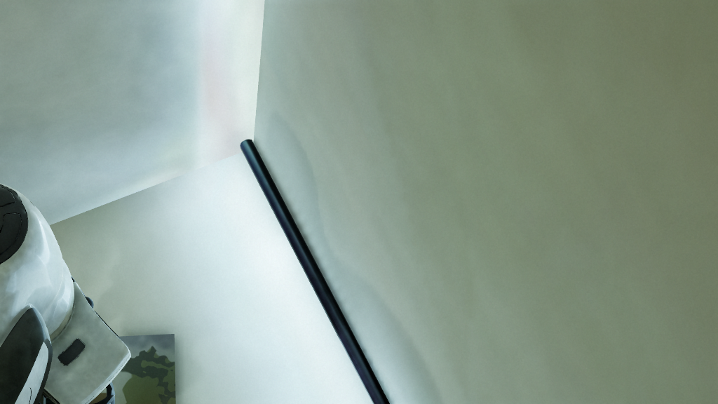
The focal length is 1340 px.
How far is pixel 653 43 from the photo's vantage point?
50.5 centimetres

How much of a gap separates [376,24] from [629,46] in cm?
29.3

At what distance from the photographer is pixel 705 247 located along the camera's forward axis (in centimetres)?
52.5

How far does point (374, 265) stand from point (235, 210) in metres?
0.282

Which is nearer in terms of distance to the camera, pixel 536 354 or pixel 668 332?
pixel 668 332

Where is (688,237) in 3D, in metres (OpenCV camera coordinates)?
(0.132, 0.014, 0.535)

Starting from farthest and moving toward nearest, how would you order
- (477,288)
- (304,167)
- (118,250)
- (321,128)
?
(118,250), (304,167), (321,128), (477,288)

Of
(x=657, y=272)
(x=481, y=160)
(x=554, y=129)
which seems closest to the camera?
(x=657, y=272)

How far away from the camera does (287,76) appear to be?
3.410 feet

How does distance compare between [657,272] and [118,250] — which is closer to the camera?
[657,272]

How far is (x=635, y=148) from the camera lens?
549mm

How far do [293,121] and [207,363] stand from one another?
25.3 centimetres

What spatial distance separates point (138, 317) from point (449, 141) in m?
0.534

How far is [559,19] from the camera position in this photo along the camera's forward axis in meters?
0.572

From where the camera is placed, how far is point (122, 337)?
1.178m

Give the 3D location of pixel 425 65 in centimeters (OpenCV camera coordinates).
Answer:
(3.7, -7.6, 74.5)

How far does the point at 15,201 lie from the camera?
33.73 inches

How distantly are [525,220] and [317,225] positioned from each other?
0.456 metres

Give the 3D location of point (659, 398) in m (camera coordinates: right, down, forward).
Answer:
(0.139, 0.091, 0.616)

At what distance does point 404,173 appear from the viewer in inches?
33.52

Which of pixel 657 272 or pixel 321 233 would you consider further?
pixel 321 233

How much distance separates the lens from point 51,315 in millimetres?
935

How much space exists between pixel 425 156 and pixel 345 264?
0.998 feet
